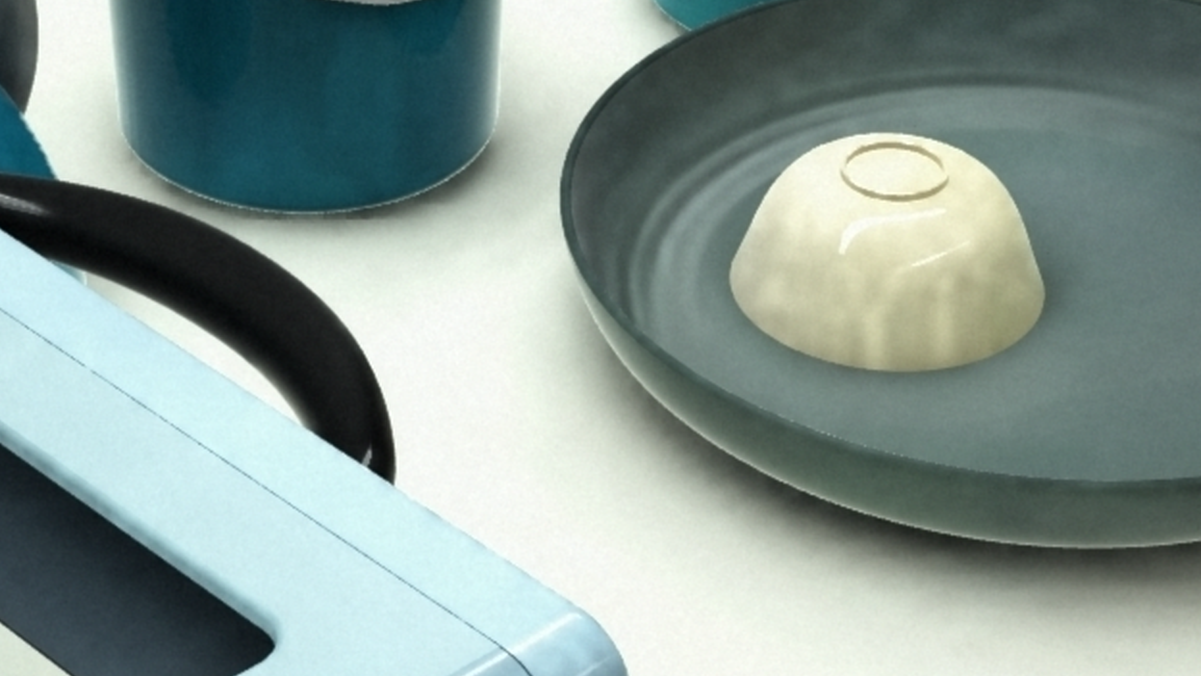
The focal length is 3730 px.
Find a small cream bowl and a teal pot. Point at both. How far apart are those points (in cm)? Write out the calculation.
Small cream bowl: pixel (826, 284), depth ≈ 94.2 cm
Teal pot: pixel (189, 37), depth ≈ 98.7 cm
Offset in the image plane ≈ 17.8 cm
Depth offset = 98.7 - 94.2 = 4.5 cm
Total distance = sqrt(offset in the image plane^2 + depth offset^2) = sqrt(17.8^2 + 4.5^2) = 18.4 cm
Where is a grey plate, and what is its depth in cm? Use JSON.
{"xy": [1186, 237], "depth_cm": 99.9}
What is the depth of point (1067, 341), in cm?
95.4
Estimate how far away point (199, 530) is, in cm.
55.3
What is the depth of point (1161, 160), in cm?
103.3
